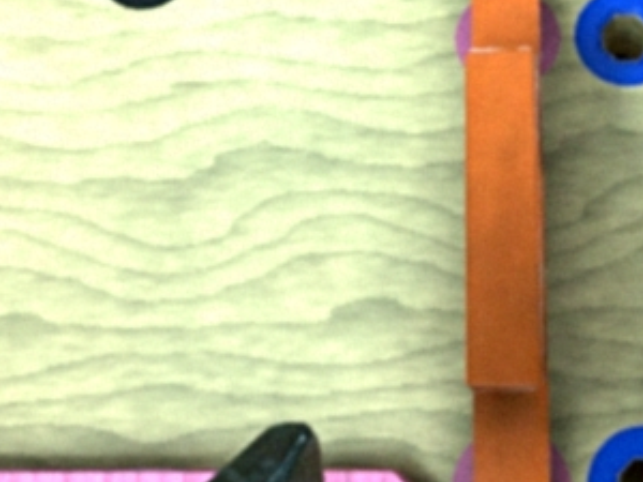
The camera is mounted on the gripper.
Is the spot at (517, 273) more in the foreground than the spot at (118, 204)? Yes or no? Yes.
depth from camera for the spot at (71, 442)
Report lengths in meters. 0.170 meters.
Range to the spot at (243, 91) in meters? 0.172 meters.
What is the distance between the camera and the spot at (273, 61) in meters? 0.171 meters.
